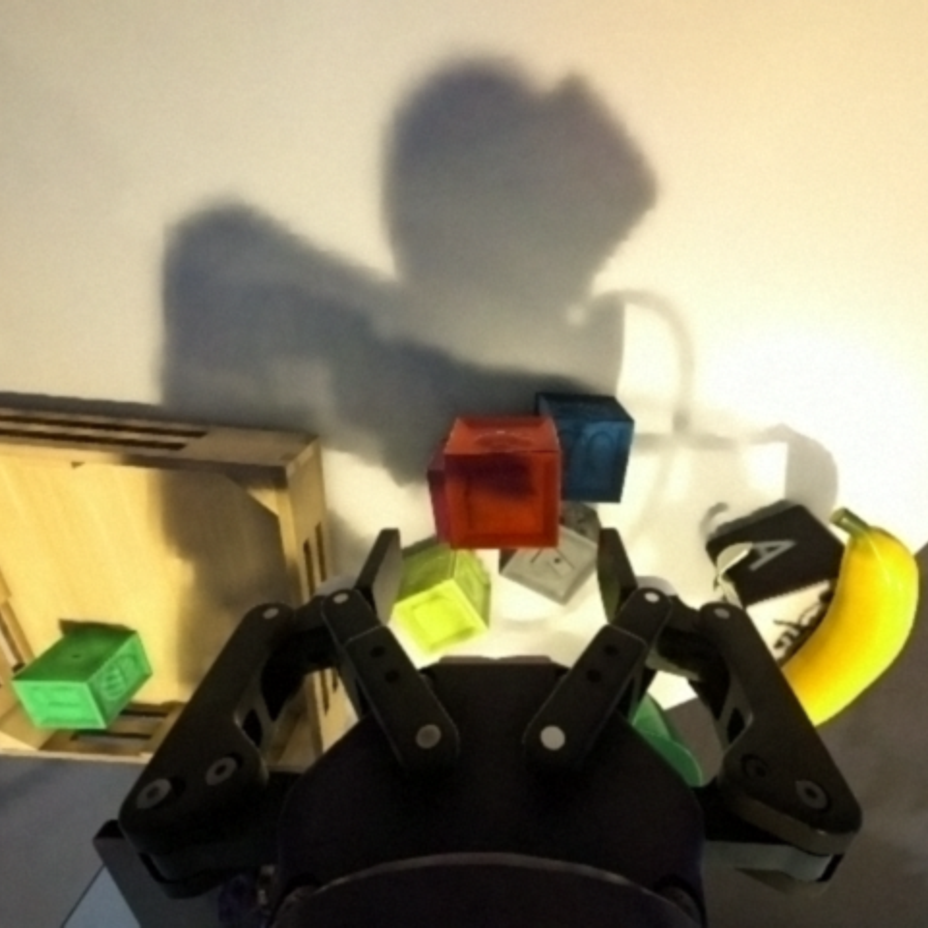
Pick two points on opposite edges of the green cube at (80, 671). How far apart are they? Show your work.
True size: about 7.7 cm
Edge pixels: (56, 642), (116, 715)
Size in pixels = sqrt((116 - 56)^2 + (715 - 642)^2) = 94 px
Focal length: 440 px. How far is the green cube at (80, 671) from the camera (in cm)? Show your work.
Distance from the camera = focal length * true size / size in pixels = 440 * 7.7 / 94 = 36.0 cm
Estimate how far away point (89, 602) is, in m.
0.37
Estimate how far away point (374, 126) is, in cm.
23.8
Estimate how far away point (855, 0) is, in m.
0.22
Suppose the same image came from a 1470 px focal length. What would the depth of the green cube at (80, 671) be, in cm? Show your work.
Distance from the camera = focal length * true size / size in pixels = 1470 * 7.7 / 94 = 120.4 cm
